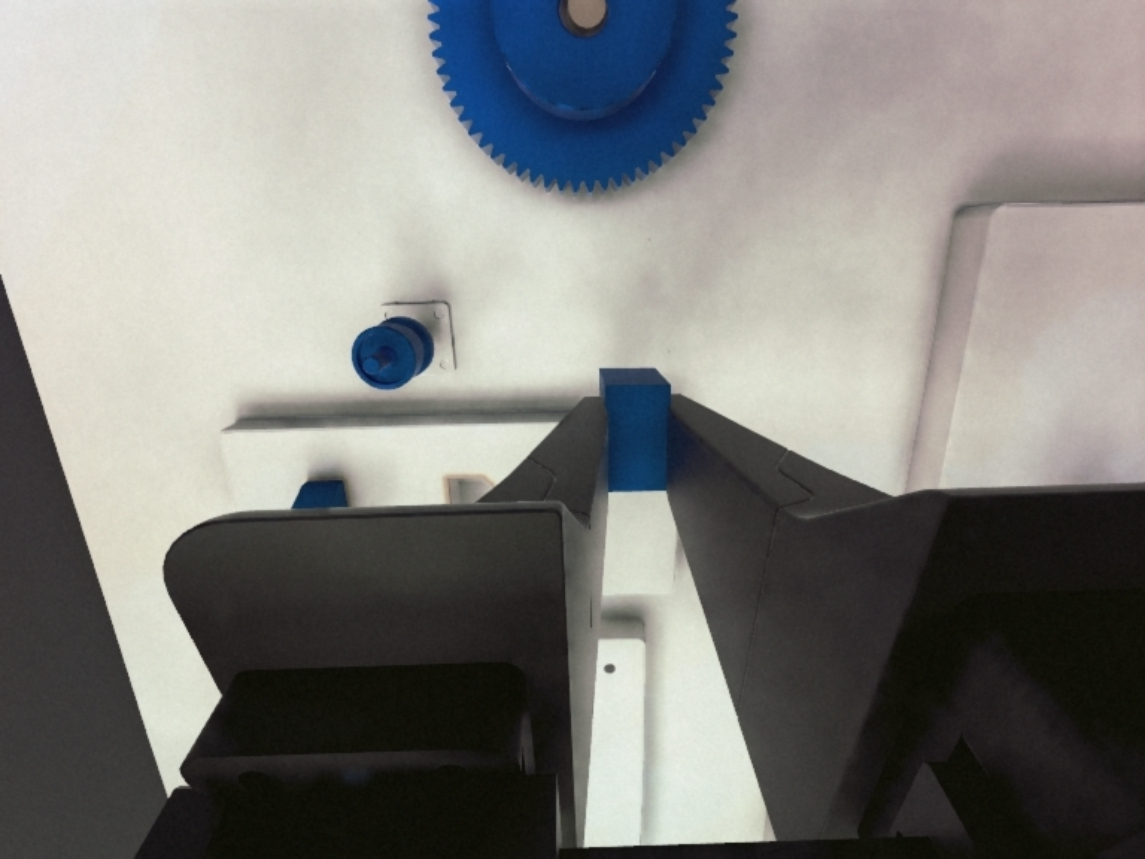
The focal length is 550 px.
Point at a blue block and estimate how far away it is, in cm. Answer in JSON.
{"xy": [643, 401], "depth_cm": 10.0}
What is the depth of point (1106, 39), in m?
0.12
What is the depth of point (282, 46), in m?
0.12
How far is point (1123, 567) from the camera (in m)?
0.04
